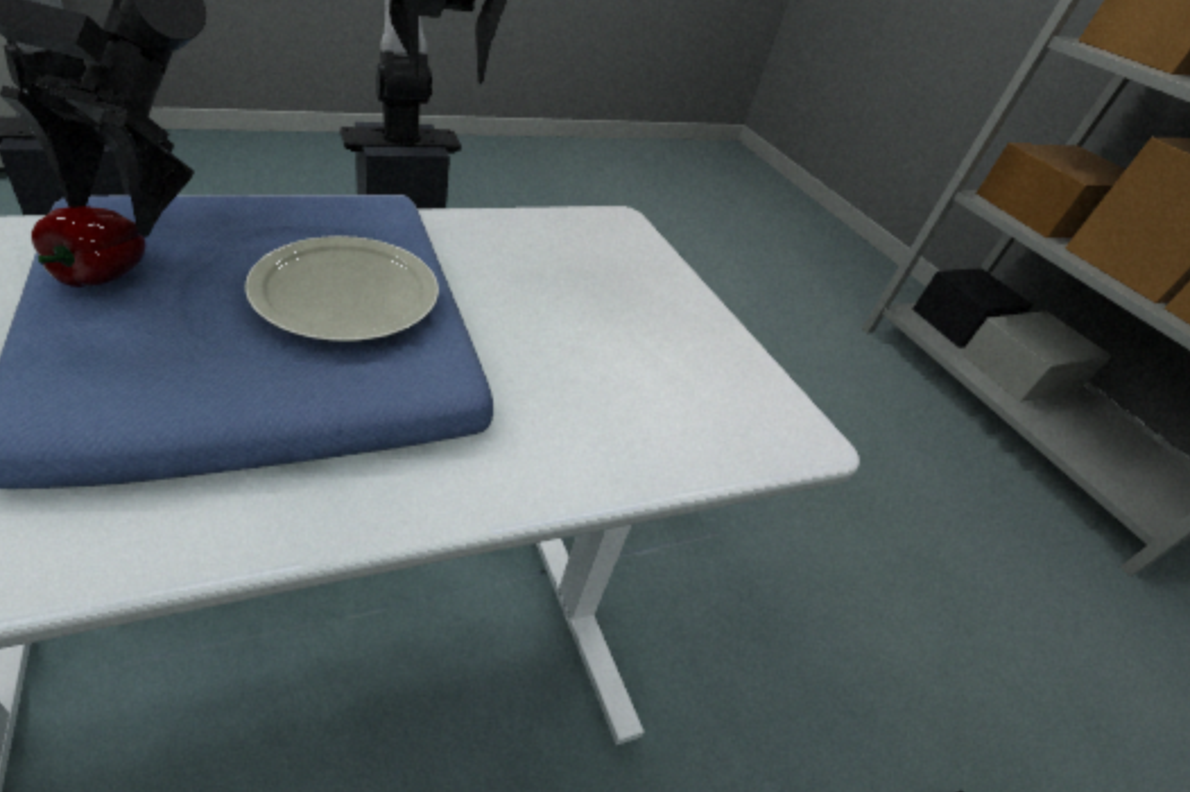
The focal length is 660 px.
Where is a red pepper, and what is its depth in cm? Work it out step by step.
Location: (116, 247)
Opposite edges: (85, 205), (92, 284)
Apparent size = √((92 - 85)² + (284 - 205)²) = 79 px
Actual size ≈ 7.6 cm
Distance = focal length · actual size / apparent size = 660 · 7.6 / 79 = 63.5 cm
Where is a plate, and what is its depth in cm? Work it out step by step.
Location: (297, 274)
Opposite edges: (247, 288), (438, 288)
Apparent size = 438 - 247 = 191 px
Actual size ≈ 19.3 cm
Distance = focal length · actual size / apparent size = 660 · 19.3 / 191 = 66.7 cm
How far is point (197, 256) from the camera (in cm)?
72.6
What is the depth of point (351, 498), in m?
0.58
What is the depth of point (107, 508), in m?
0.54
